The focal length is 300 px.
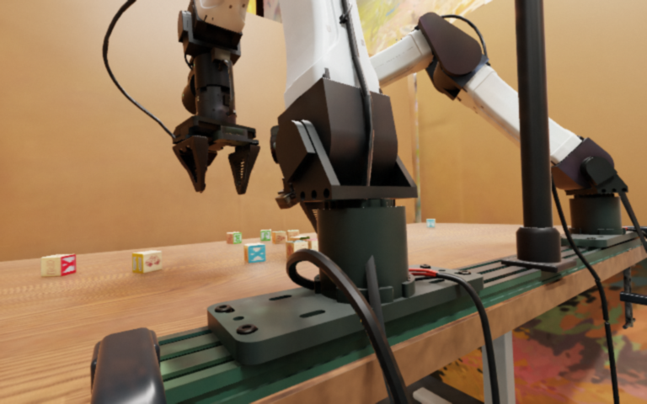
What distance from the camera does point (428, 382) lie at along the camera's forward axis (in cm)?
139.3

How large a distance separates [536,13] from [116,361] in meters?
0.455

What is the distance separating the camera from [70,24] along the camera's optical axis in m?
0.765

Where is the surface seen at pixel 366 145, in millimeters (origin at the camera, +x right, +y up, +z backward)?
(29, 39, -207)

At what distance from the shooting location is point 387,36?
5.333 feet

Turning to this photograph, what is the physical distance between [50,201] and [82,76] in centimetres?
32.4

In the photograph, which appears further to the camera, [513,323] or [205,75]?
[205,75]

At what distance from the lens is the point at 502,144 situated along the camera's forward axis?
1139 millimetres

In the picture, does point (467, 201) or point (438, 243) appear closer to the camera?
point (438, 243)

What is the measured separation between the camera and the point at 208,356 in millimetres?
148

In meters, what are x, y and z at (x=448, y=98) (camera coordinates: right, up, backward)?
(0.541, 0.447, -1.318)

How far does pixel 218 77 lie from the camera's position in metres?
0.447

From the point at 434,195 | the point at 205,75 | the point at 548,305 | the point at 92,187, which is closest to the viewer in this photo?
the point at 548,305

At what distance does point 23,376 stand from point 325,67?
0.843 ft

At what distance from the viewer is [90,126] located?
0.776 meters

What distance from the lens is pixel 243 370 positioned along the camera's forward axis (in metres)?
0.139

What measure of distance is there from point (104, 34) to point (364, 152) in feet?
3.069
